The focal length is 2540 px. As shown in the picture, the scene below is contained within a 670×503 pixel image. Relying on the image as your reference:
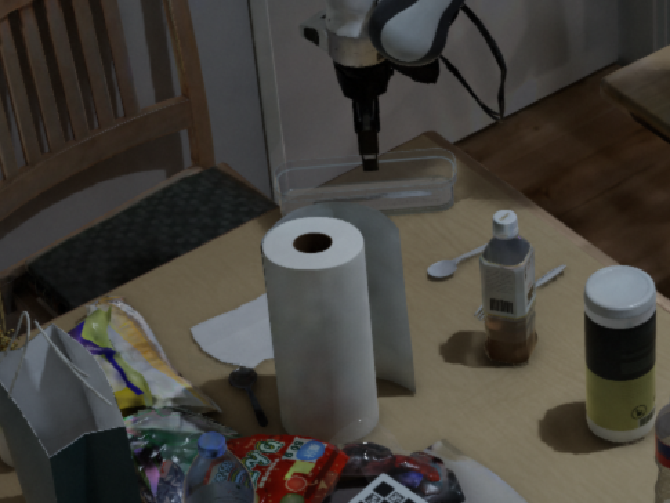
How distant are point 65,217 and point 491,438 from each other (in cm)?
126.7

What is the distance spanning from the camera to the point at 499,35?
15.722 feet

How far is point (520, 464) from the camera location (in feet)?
10.095

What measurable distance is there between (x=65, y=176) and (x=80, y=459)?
1.305 m

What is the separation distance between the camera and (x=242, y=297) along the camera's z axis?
3.370 meters

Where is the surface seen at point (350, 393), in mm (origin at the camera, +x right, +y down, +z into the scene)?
(18, 172, 3083)

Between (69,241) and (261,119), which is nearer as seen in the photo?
(69,241)

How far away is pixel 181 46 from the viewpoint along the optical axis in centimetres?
403.3

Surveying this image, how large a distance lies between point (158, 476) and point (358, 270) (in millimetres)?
352

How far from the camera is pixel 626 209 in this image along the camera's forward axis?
15.360 feet

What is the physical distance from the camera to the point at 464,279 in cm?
336.1

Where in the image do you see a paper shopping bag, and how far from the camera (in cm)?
(36, 377), 295.1 cm

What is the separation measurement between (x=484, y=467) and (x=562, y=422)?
12.8 cm

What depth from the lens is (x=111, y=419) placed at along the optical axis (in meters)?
2.904

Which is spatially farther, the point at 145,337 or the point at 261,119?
the point at 261,119

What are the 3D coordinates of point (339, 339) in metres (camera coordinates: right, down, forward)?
(0.005, 0.105, 3.027)

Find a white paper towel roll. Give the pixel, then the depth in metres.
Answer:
(322,304), 2.991 metres

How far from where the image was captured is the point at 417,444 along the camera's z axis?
312.0 centimetres

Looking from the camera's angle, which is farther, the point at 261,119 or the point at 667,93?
the point at 261,119
